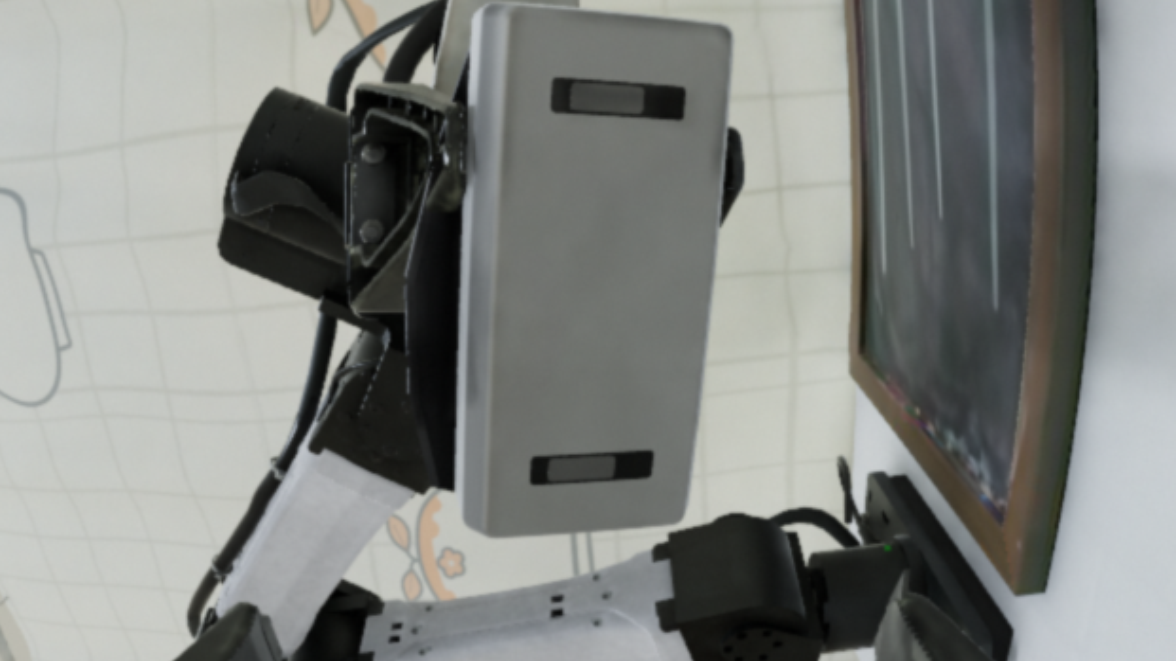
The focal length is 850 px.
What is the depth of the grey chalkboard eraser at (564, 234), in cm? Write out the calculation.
True size ≈ 10.7 cm
Edge pixels: (534, 535), (587, 7)
Apparent size = √((587 − 534)² + (535 − 7)²) = 531 px
Depth = focal length × true size ÷ apparent size = 850 × 10.7 ÷ 531 = 17.1 cm
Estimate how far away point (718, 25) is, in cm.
16.0
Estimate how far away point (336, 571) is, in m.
0.412
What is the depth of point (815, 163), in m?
0.613
